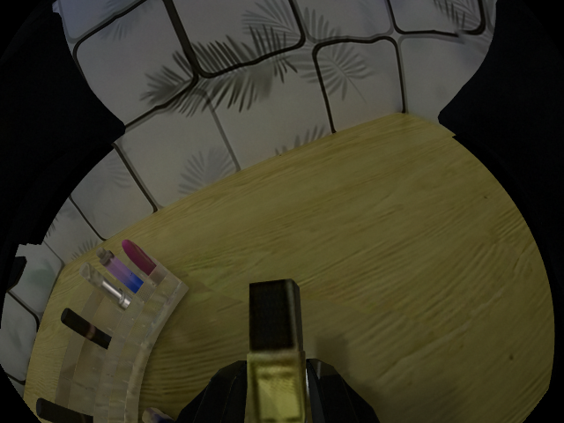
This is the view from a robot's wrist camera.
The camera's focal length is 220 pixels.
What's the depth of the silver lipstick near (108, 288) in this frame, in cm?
17.5 cm
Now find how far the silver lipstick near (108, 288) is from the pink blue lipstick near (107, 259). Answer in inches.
1.2 in
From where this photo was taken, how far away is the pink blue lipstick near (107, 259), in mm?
179 mm
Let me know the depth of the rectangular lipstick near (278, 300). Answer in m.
0.087 m
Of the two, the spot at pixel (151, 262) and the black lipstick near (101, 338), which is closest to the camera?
The black lipstick near (101, 338)
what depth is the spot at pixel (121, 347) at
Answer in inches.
6.5 in
